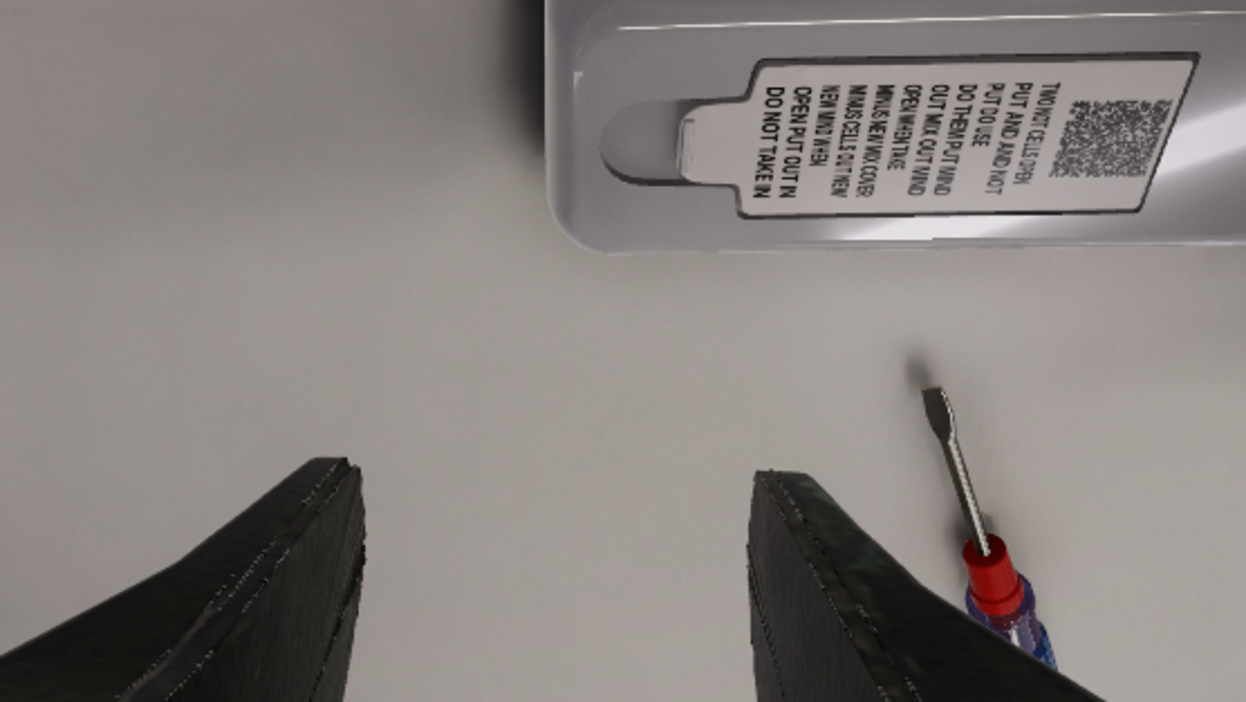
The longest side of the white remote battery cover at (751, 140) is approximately 63 mm.
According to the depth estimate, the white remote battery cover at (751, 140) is 184 mm from the camera.
